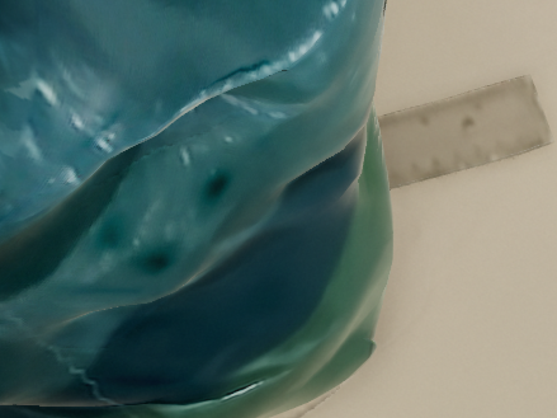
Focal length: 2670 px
> the depth at the surface at column 288, row 217?
1. 157.7 cm
2. 105.6 cm
2. 105.6 cm
> Compute the depth of the small grey ruler at column 490, row 122 in camera coordinates.
1. 70.7 cm
2. 121.9 cm
3. 41.0 cm
4. 210.2 cm
2. 121.9 cm
> How far from the camera would you say the surface at column 204, row 103 is?
1. 100.2 cm
2. 50.6 cm
3. 25.6 cm
1. 100.2 cm
> Say the depth of the surface at column 230, row 325.
1. 106.4 cm
2. 51.3 cm
1. 106.4 cm
> Let me check the distance from the surface at column 279, row 268 to the small grey ruler at column 490, row 122.
1. 33.3 cm
2. 19.0 cm
3. 6.2 cm
4. 10.8 cm
2. 19.0 cm
> the depth at the surface at column 265, row 67?
1. 96.6 cm
2. 47.8 cm
1. 96.6 cm
> What's the z-distance of the surface at column 279, row 268 from the camera?
1. 106.8 cm
2. 60.2 cm
1. 106.8 cm
> What's the z-distance of the surface at column 255, row 6 from the camera?
1. 44.9 cm
2. 97.4 cm
3. 211.3 cm
2. 97.4 cm
